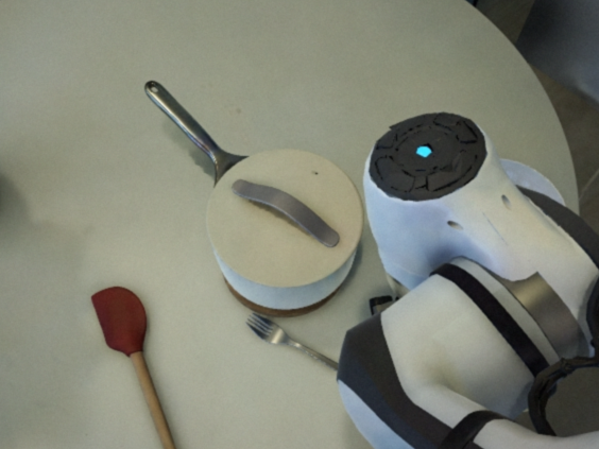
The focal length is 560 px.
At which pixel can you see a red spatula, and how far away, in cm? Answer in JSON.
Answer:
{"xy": [110, 307], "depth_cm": 76.7}

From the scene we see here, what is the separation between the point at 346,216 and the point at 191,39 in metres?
0.519

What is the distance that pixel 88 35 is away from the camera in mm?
1022

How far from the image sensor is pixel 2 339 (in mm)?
759

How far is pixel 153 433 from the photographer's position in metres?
0.702

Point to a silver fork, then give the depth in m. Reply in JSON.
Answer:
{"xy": [276, 334], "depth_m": 0.759}

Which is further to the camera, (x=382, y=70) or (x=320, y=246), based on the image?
(x=382, y=70)

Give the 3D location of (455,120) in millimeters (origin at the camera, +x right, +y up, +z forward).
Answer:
(92, 62, 331)

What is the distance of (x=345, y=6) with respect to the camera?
1056 mm

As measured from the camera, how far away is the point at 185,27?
1032mm

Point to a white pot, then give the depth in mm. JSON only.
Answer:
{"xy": [290, 300], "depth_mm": 708}

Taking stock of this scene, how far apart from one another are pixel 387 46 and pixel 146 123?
0.449 metres

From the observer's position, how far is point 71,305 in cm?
78.1

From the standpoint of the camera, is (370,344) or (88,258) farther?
(88,258)

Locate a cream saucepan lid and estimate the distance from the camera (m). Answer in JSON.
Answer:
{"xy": [319, 224], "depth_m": 0.685}

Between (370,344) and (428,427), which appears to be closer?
(428,427)

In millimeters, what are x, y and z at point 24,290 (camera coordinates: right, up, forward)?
(-391, -94, 792)

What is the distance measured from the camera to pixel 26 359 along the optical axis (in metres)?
0.746

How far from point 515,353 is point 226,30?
2.893 ft

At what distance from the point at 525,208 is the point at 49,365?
659 millimetres

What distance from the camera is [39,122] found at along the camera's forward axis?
0.930m
